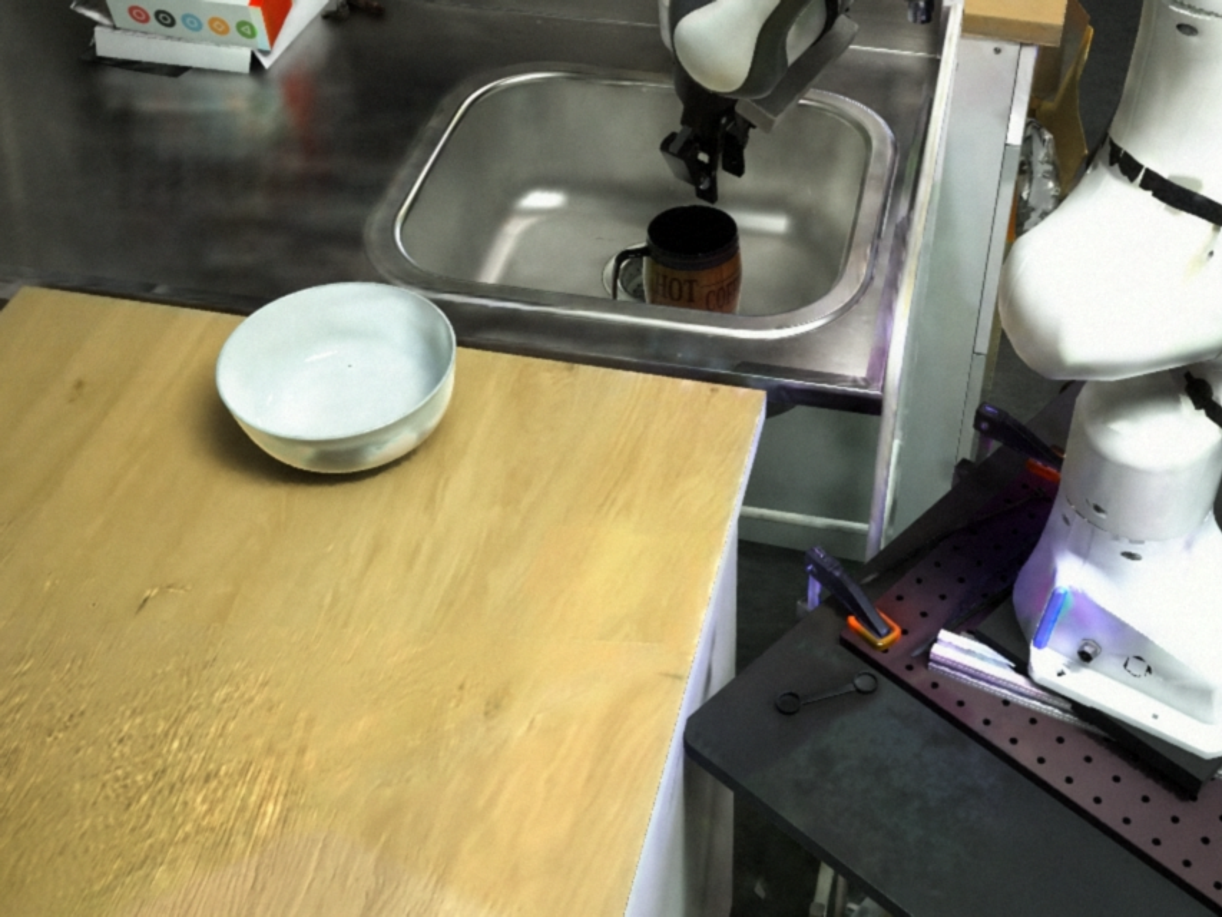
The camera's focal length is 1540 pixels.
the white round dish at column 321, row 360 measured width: 0.2 m
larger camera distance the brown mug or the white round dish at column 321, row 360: the brown mug
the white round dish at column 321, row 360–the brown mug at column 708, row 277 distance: 0.4 m
